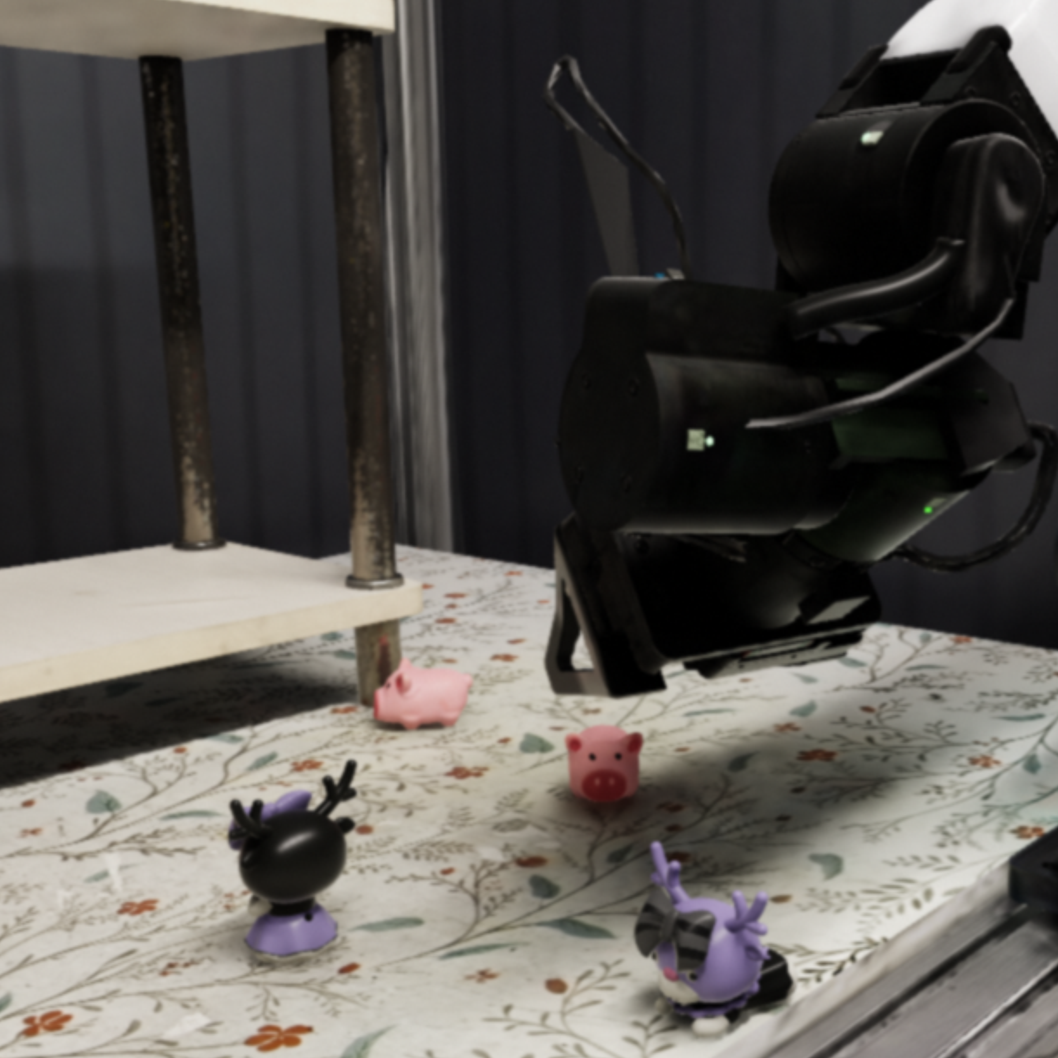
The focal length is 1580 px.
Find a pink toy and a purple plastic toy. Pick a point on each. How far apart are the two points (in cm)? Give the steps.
Pink toy: pixel (409, 695), depth ≈ 77.3 cm
Purple plastic toy: pixel (731, 975), depth ≈ 47.1 cm
Offset across the image ≈ 17.4 cm
Depth offset = 77.3 - 47.1 = 30.2 cm
Distance = √(offset across the image² + depth offset²) = √(17.4² + 30.2²) = 34.9 cm
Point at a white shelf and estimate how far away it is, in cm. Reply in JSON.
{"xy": [6, 617], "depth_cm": 72.9}
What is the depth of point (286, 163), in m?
1.17
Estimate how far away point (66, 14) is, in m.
0.70
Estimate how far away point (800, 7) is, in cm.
101.3
